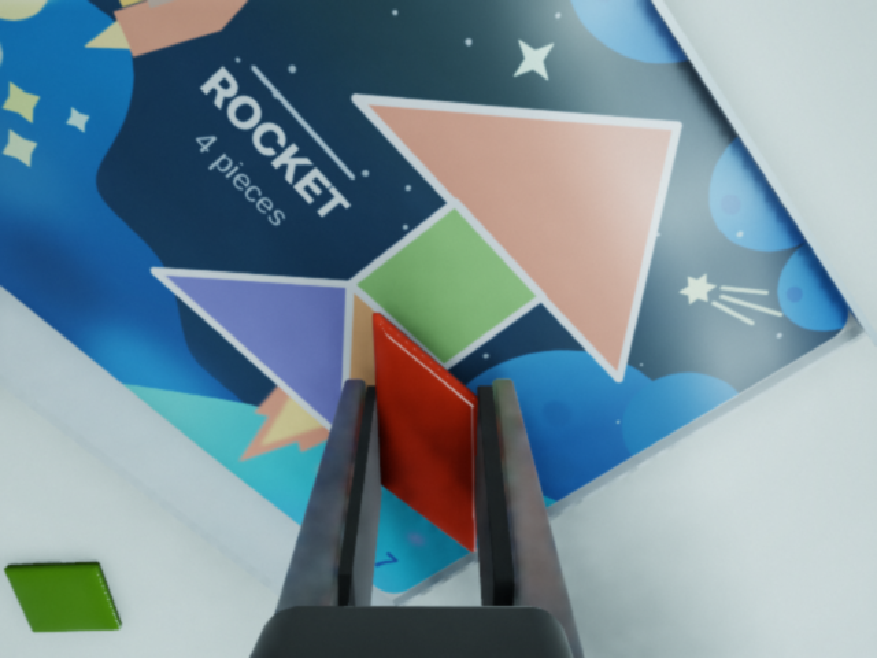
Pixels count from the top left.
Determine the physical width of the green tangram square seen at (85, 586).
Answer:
3.0 centimeters
